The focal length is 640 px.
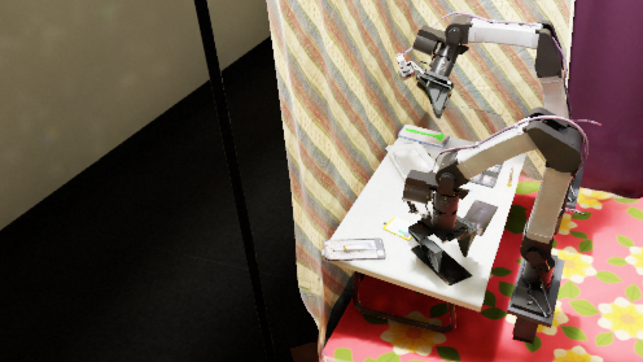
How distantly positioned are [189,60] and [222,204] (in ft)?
3.019

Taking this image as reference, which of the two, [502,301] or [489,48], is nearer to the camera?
[502,301]

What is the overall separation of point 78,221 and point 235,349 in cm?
93.9

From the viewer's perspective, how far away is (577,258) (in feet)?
6.123

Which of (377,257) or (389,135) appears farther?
(389,135)

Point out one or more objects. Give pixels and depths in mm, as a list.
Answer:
- open phone chassis (372, 254): 1631 mm
- display panel (476, 213): 1773 mm

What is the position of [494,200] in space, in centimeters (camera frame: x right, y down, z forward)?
(48.7, 5.3, 182.6)

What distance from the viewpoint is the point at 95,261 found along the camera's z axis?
6.924 feet

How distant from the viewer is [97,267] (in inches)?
81.88

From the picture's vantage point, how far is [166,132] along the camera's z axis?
2.842m

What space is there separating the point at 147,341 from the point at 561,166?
116.7 cm

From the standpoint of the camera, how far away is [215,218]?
2248 millimetres

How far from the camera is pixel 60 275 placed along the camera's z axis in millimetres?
2066

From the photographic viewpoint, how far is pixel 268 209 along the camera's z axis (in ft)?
7.420

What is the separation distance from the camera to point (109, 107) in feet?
8.247

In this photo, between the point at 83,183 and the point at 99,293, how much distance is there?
61.8 centimetres

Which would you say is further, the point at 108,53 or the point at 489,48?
the point at 108,53

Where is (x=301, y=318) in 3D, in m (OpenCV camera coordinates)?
(-0.056, 0.376, 1.792)
